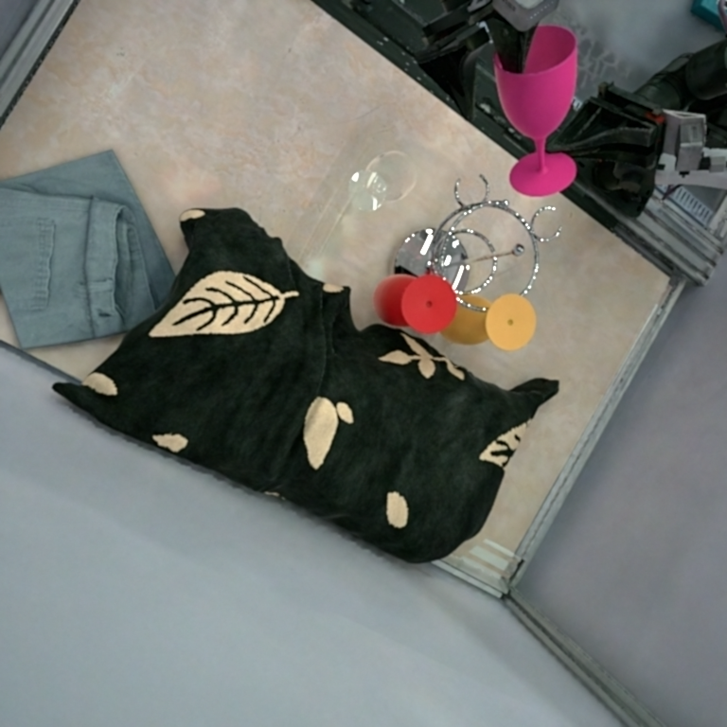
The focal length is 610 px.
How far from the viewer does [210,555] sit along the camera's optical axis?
0.61 m

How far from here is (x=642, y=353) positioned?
1.21m

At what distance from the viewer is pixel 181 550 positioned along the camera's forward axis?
1.892ft

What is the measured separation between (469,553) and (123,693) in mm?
902

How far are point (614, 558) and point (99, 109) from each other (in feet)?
3.62

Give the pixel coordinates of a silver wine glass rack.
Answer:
[413,259]

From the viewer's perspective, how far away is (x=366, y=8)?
3.291ft

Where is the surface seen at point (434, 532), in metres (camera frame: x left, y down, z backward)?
(-0.111, 0.263, -0.955)

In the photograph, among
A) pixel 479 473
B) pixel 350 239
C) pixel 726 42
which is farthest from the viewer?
pixel 350 239

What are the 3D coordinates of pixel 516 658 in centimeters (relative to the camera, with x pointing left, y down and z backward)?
(-22.0, 42.5, -88.4)

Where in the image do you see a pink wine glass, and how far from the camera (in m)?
[545,82], 0.613 m

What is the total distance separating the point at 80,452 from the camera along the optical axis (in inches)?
26.89

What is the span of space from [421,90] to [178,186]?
43.6 centimetres

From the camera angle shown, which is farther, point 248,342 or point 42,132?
point 42,132

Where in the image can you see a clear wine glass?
(401, 173)

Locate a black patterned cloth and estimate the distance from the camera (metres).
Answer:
(229, 352), 0.827 metres

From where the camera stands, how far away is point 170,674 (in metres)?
0.38

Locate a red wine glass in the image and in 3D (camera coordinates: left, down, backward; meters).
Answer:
[392,305], at (-0.042, -0.086, -0.902)

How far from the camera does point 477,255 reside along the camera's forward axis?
1.10 metres

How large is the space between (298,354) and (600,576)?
67.4 centimetres

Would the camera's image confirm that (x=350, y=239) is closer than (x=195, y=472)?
No

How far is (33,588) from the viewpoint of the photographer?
1.275 ft
